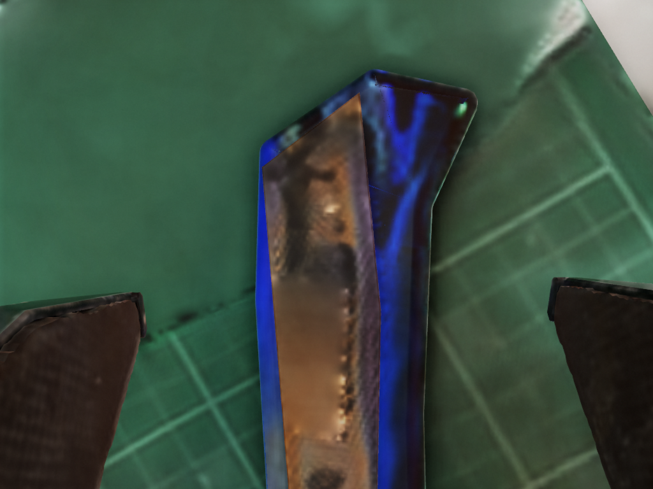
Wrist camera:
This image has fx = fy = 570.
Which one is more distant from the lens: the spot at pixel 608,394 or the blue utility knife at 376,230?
The blue utility knife at 376,230.

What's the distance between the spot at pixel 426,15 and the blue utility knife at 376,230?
Roughly 0.051 m.

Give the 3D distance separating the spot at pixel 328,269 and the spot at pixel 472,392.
Roughly 0.044 m.

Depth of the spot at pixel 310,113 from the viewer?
Roughly 0.112 m.

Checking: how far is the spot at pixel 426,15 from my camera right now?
Roughly 0.124 m.

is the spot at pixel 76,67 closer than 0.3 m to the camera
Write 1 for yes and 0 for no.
1

